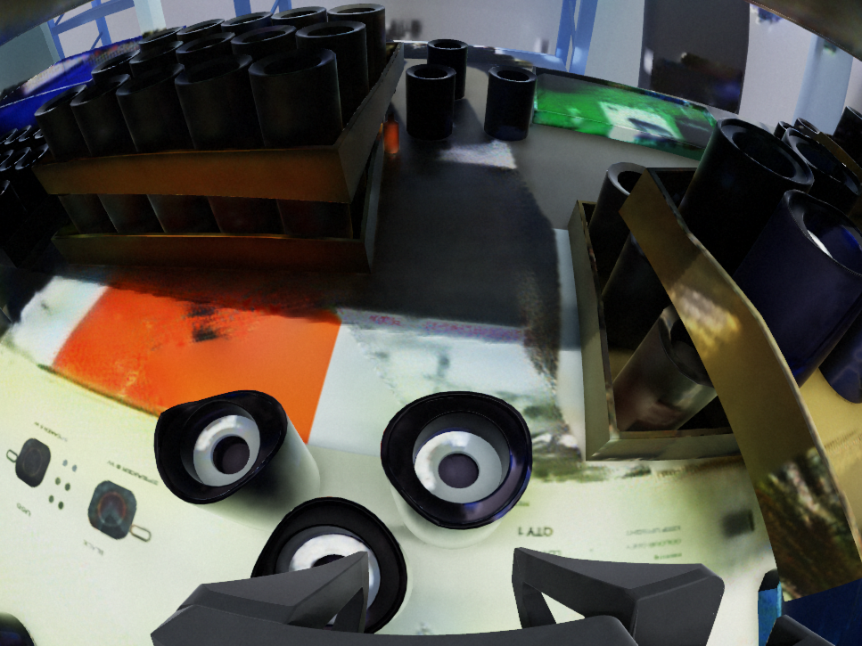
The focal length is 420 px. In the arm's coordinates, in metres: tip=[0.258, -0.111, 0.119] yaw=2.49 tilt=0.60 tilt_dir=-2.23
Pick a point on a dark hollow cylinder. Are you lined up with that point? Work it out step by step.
Dark hollow cylinder: at (429, 469)
Going straight down, the gripper lands at: (426, 577)
Offset right in the picture ≈ 0.000 m
Offset up in the picture ≈ 0.072 m
Picture right, in the arm's axes = (cos(yaw), sin(yaw)) = (cos(2.49), sin(2.49)) = (-0.795, 0.606)
Picture up, in the arm's axes = (-sin(yaw), cos(yaw)) = (-0.606, -0.795)
Move = offset right × picture right + offset up × picture up = 0.000 × (-0.795, 0.606) + 0.072 × (-0.606, -0.795) = (-0.044, -0.057) m
Target = tip + move = (0.258, -0.111) + (-0.044, -0.057) = (0.214, -0.168) m
Distance to move = √((-0.044)² + (-0.057)²) = 0.072 m
Lined up (within 0.02 m)? 0.072 ≥ 0.02, so no
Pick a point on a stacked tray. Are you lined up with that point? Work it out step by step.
Stacked tray: at (305, 166)
Going straight down, the gripper lands at: (426, 577)
Offset right in the picture ≈ -0.110 m
Offset up in the picture ≈ 0.316 m
Picture right, in the arm's axes = (cos(yaw), sin(yaw)) = (cos(2.49), sin(2.49)) = (-0.795, 0.606)
Picture up, in the arm's axes = (-sin(yaw), cos(yaw)) = (-0.606, -0.795)
Move = offset right × picture right + offset up × picture up = -0.110 × (-0.795, 0.606) + 0.316 × (-0.606, -0.795) = (-0.104, -0.318) m
Target = tip + move = (0.258, -0.111) + (-0.104, -0.318) = (0.154, -0.429) m
Distance to move = √((-0.104)² + (-0.318)²) = 0.335 m
Lined up (within 0.02 m)? 0.335 ≥ 0.02, so no
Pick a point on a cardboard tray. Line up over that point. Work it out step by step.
Cardboard tray: at (612, 445)
Going straight down, the gripper lands at: (426, 577)
Offset right in the picture ≈ 0.150 m
Offset up in the picture ≈ 0.090 m
Picture right, in the arm's axes = (cos(yaw), sin(yaw)) = (cos(2.49), sin(2.49)) = (-0.795, 0.606)
Picture up, in the arm's axes = (-sin(yaw), cos(yaw)) = (-0.606, -0.795)
Move = offset right × picture right + offset up × picture up = 0.150 × (-0.795, 0.606) + 0.090 × (-0.606, -0.795) = (-0.174, 0.019) m
Target = tip + move = (0.258, -0.111) + (-0.174, 0.019) = (0.084, -0.092) m
Distance to move = √((-0.174)² + 0.019²) = 0.175 m
Lined up to begin with (within 0.02 m)? 0.175 ≥ 0.02, so no
